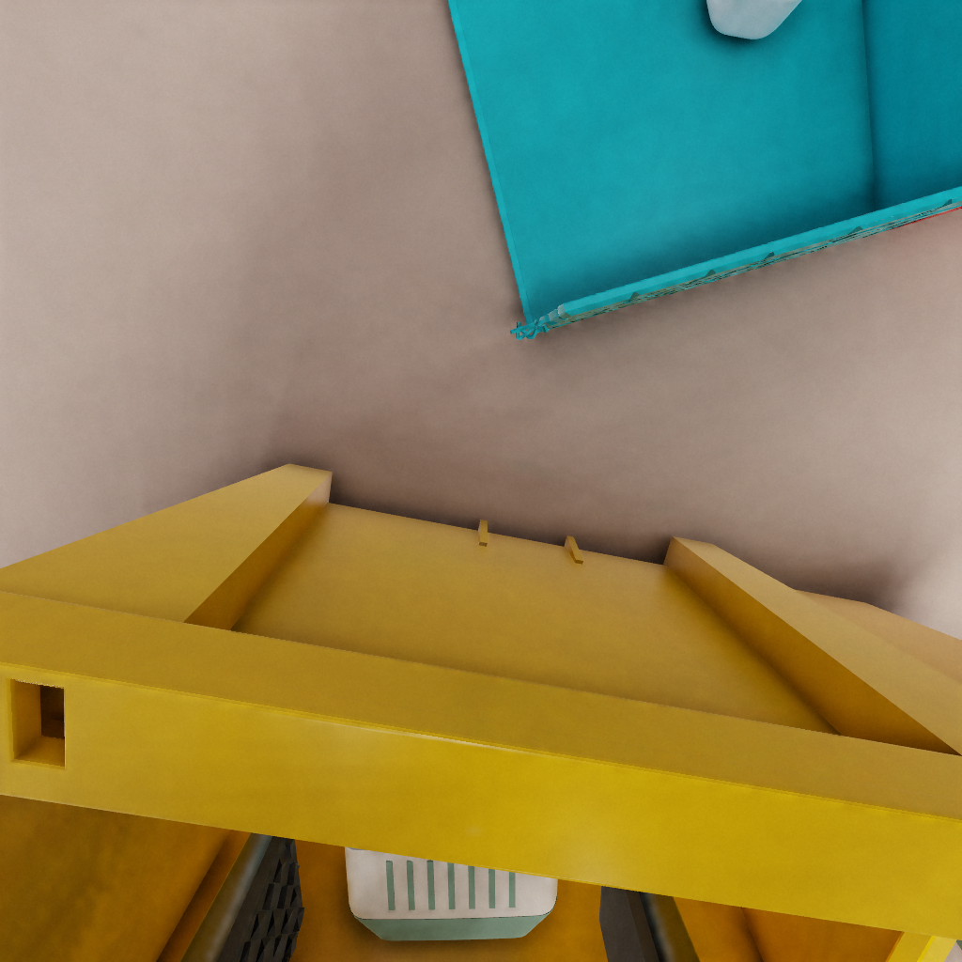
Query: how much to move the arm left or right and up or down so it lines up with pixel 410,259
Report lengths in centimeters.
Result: 0.9 cm to the left, 11.4 cm up
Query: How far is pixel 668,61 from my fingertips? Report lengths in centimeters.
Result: 15.5 cm
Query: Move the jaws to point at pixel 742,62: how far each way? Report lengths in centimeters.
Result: 5.3 cm to the right, 14.7 cm up
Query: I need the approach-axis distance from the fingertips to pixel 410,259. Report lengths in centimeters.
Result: 3.3 cm
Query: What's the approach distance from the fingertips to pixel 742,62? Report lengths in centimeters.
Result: 3.1 cm
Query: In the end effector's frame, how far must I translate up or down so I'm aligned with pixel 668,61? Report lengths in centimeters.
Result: 14.7 cm up
